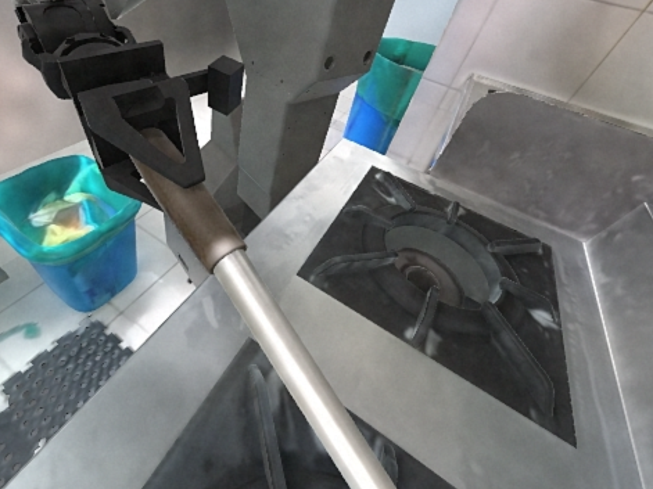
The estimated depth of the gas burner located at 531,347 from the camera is 44.2 cm.
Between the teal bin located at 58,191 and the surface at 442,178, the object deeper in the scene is the teal bin located at 58,191.
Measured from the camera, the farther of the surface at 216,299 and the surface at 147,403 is the surface at 216,299.
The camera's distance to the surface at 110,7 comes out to 45.6 cm.
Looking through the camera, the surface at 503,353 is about 42.0 cm away.
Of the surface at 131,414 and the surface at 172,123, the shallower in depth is the surface at 172,123.
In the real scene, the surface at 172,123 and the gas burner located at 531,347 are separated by 45.7 cm, point to point.
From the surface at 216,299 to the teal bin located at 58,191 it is 98.8 cm.
